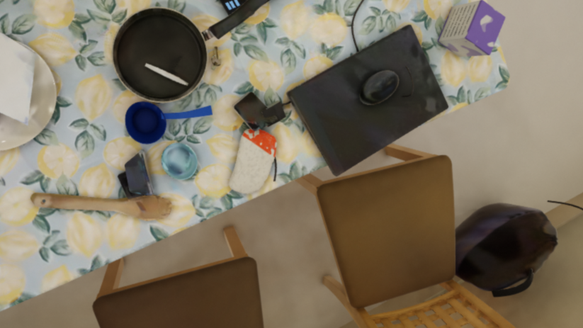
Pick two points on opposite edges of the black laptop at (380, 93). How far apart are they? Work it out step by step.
True size: about 33.5 cm
Opposite edges: (309, 135), (429, 66)
Size in pixels = sqrt((429 - 309)^2 + (135 - 66)^2) = 138 px
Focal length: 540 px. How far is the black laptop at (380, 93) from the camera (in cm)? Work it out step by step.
Distance = focal length * true size / size in pixels = 540 * 33.5 / 138 = 131.1 cm
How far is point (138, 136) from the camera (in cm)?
110.3
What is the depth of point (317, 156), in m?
1.249
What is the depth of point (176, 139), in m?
1.156
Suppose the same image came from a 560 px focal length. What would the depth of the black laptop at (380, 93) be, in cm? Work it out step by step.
Distance = focal length * true size / size in pixels = 560 * 33.5 / 138 = 135.9 cm
